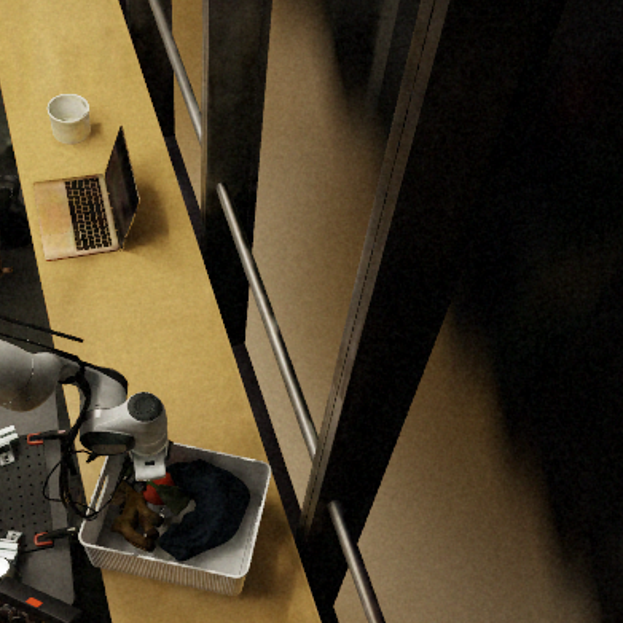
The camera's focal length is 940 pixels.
(1) Give me the depth of the spot at (102,18).
Options: 2111 cm | 1141 cm | 333 cm | 617 cm
Solution: 333 cm
(2) Taking depth into account, what's the distance between the laptop at (61,201) and the brown plush animal at (144,515)?
Options: 107 cm | 211 cm
Solution: 107 cm
(3) Depth comparison between the white cup at (72,110) and the brown plush animal at (144,515): which is farther?
Options: the white cup | the brown plush animal
Solution: the white cup
(4) How far away does the spot at (418,177) sit from the point where this was shot?
Options: 127 cm | 39 cm | 70 cm | 229 cm
Solution: 127 cm
(5) Quick sanity check: the dark blue cloth at (230,496) more than 400 cm out from the camera?
Options: No | Yes
Solution: No
(6) Compare the depth of the spot at (51,615) and the spot at (286,357); which is closer to the camera?
Options: the spot at (51,615) | the spot at (286,357)
Solution: the spot at (51,615)
(7) Which is nearer to us in this shot, the spot at (448,249) or the laptop at (61,201)?
Options: the spot at (448,249) | the laptop at (61,201)
Solution: the spot at (448,249)
(8) How far apart are the spot at (448,249) and the white cup at (72,110) in real space, point to point?
Options: 193 cm | 282 cm
Solution: 193 cm
